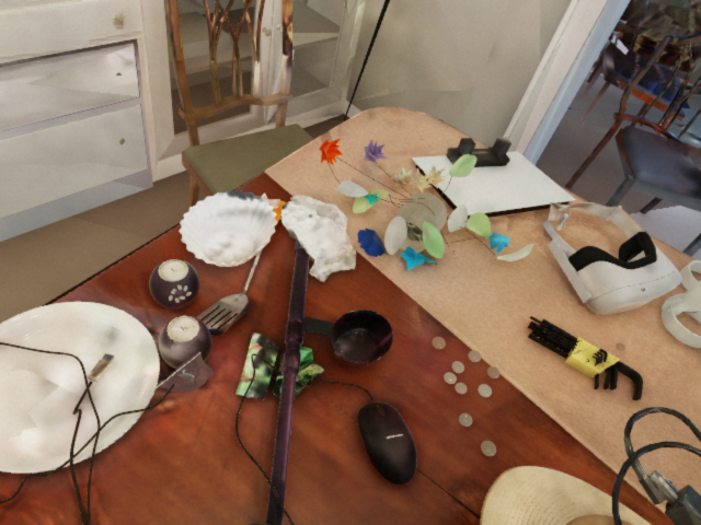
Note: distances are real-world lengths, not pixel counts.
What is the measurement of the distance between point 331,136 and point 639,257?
657mm

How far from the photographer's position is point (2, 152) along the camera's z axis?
1484 mm

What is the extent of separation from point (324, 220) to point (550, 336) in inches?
16.37

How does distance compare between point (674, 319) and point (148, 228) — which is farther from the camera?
point (148, 228)

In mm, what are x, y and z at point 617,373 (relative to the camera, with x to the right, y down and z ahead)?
(420, 175, 779)

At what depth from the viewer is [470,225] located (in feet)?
2.966

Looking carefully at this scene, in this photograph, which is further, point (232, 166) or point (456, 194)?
point (232, 166)

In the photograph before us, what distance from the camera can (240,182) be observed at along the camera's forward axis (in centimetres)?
143.8

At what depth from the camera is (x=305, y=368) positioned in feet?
2.195

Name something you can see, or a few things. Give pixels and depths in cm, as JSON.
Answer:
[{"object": "chair", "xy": [228, 174], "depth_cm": 145.0}, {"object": "flat green packet", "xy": [259, 342], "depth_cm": 69.1}, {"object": "flower decoration", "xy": [423, 218], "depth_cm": 84.7}, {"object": "white fluted container", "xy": [217, 236], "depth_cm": 82.1}, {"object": "vr headset", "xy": [620, 276], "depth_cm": 82.2}, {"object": "black computer mouse", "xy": [393, 445], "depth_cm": 60.9}]

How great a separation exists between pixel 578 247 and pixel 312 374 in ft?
2.111

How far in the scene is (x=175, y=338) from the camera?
0.618 m

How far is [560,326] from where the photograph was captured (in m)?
0.845

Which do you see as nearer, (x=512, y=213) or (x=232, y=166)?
(x=512, y=213)

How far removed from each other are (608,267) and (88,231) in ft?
5.511

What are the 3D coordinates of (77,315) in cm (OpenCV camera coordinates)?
(-36.1, 7.0, 65.3)

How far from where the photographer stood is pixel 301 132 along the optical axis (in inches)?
65.82

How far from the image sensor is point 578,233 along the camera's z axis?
103.6cm
